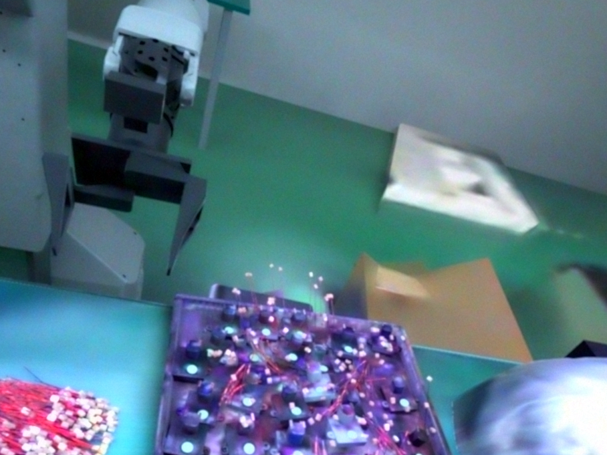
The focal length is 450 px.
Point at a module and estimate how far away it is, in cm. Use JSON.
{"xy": [186, 366], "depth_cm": 47.8}
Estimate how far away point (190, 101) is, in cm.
48.2
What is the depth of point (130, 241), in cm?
119.5
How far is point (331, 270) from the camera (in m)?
2.01
